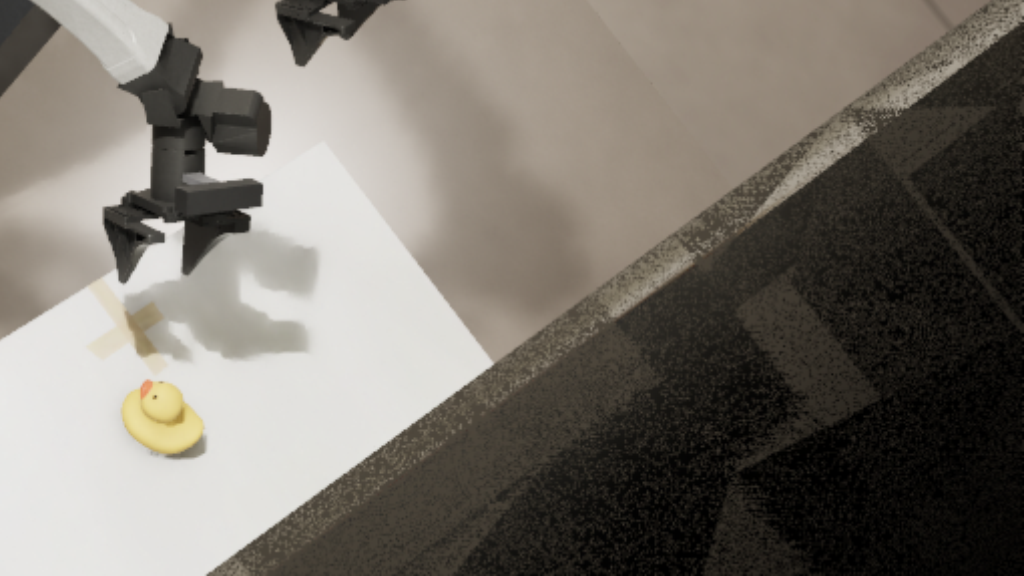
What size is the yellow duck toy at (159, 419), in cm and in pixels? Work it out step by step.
Real size: about 8.8 cm
Edges: (138, 389), (183, 451)
Size in pixels = sqrt((183 - 138)^2 + (451 - 389)^2) = 77 px
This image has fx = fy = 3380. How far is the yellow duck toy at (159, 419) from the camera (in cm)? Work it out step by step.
Depth = focal length * real size / size in pixels = 3380 * 8.8 / 77 = 386.3 cm
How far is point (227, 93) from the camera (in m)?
3.497
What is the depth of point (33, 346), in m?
3.723
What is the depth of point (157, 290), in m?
3.844
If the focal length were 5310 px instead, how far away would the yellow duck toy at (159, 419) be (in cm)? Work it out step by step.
Depth = focal length * real size / size in pixels = 5310 * 8.8 / 77 = 606.9 cm
